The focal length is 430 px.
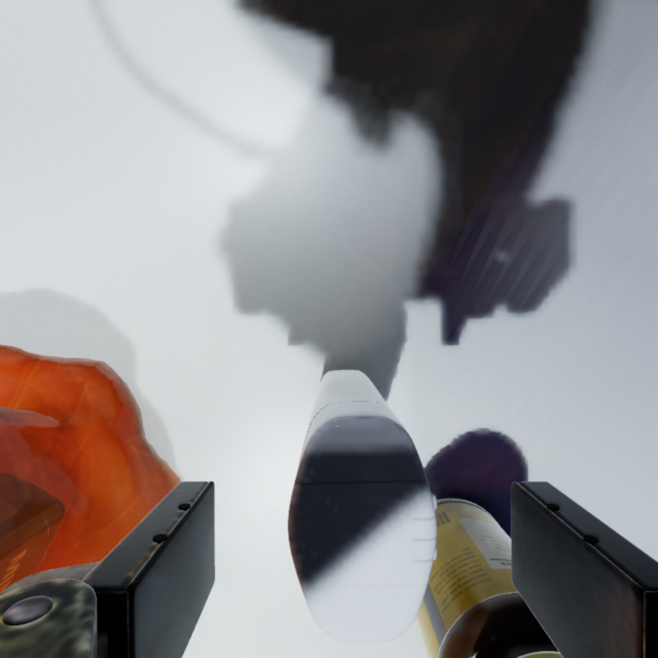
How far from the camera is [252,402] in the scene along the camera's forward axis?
0.206m

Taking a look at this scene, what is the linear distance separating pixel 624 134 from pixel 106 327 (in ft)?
0.860

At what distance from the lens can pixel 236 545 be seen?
0.676 feet

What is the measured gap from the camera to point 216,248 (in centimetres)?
20.7

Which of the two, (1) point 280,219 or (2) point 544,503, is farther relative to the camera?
(1) point 280,219

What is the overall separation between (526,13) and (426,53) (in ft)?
0.168

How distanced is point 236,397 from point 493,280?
0.438ft

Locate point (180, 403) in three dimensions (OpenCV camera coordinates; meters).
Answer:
(-0.071, 0.036, 0.206)

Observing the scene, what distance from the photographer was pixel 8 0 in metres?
0.207

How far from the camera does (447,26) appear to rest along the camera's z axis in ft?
0.678

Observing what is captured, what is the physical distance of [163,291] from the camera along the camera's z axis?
0.207m

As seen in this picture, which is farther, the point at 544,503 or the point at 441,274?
the point at 441,274

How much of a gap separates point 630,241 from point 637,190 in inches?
0.95

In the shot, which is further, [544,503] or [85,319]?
[85,319]

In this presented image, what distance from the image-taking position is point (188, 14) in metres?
0.207

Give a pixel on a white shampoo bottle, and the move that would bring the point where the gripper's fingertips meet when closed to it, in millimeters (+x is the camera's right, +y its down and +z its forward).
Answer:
(360, 385), offset (3, -23, 49)

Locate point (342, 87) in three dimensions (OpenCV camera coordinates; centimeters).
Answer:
(0.6, -11.5, 20.7)

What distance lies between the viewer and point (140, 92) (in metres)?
0.207
